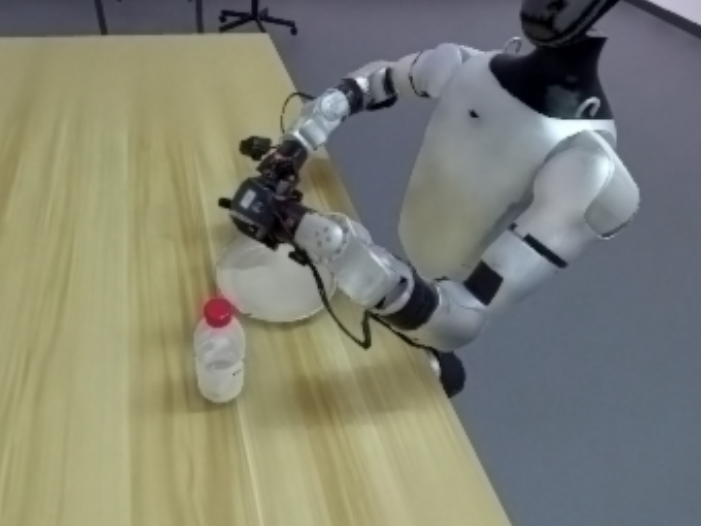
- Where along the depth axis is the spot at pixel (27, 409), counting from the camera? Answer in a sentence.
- Along the camera's viewing axis, the spot at pixel (27, 409) is 18.8 inches out.
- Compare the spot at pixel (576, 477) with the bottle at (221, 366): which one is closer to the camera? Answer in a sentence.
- Of the spot at pixel (576, 477) and the bottle at (221, 366), the one in front from the camera's view is the bottle at (221, 366).
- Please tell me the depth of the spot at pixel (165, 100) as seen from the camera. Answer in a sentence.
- The distance between the lens and the spot at pixel (165, 100) is 40.7 inches.
